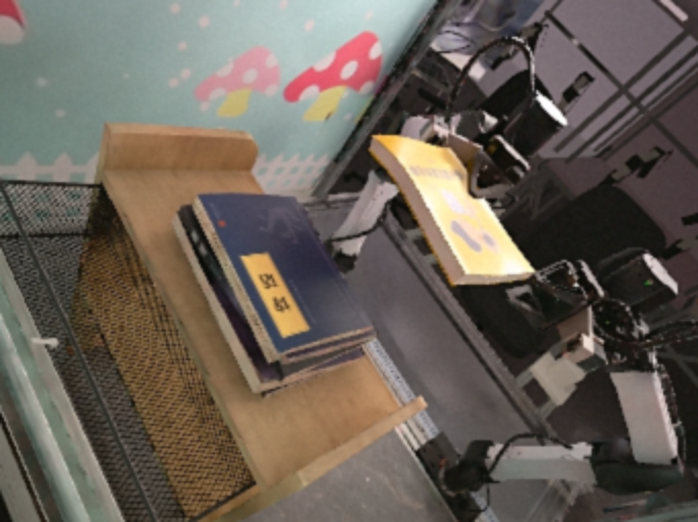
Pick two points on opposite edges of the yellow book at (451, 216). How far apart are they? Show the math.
Physical span ~ 21.5 cm
Endpoints: (395, 135), (496, 282)
Apparent span = sqrt((496 - 395)**2 + (282 - 135)**2) = 178 px
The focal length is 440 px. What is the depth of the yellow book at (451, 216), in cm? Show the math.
Distance from the camera = focal length * physical span / apparent span = 440 * 21.5 / 178 = 53.1 cm
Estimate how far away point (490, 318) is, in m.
2.102
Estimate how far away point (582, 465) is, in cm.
80.3
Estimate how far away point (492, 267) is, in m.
0.489
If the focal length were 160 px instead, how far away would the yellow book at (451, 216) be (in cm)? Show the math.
Distance from the camera = focal length * physical span / apparent span = 160 * 21.5 / 178 = 19.3 cm
